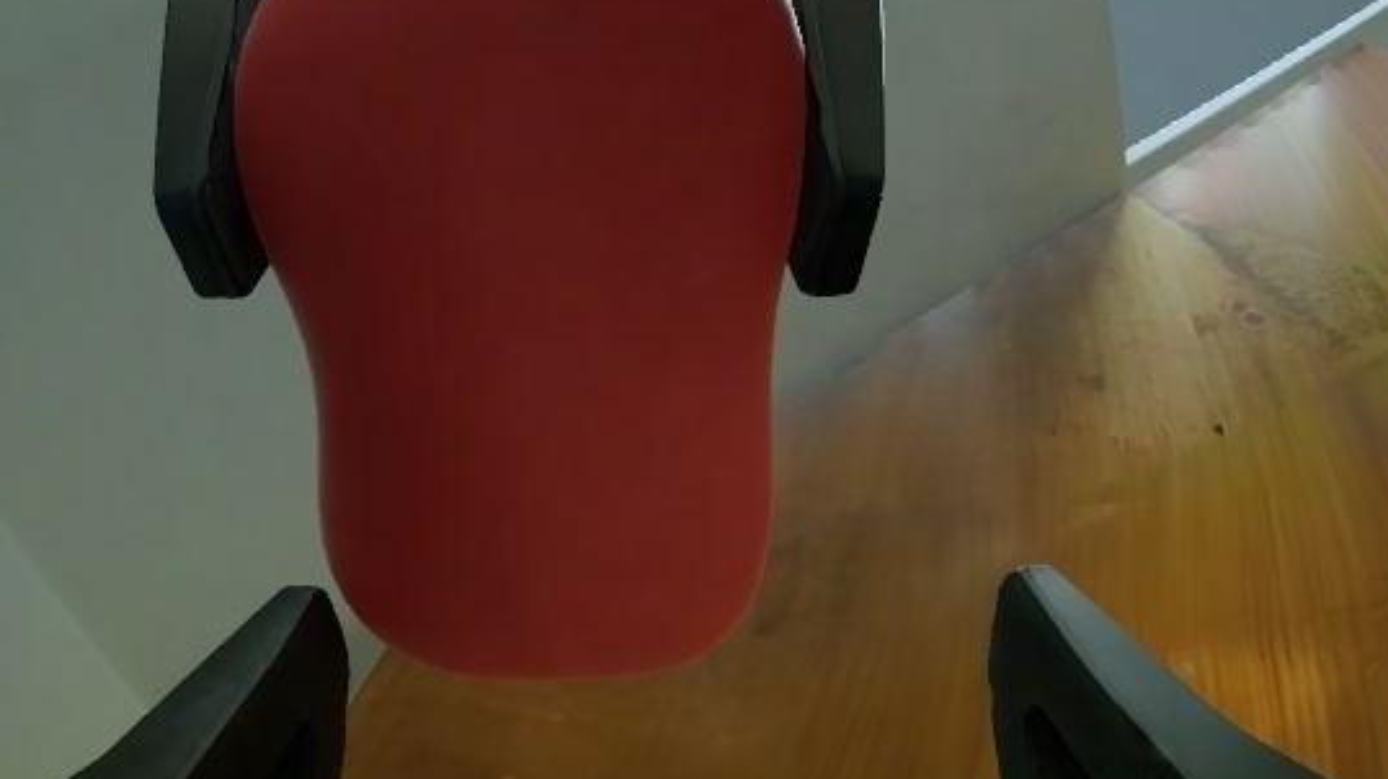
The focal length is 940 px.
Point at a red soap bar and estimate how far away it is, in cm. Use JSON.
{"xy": [612, 176], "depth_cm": 7.1}
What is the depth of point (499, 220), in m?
0.07
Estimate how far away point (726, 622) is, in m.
0.10
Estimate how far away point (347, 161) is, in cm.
6.9
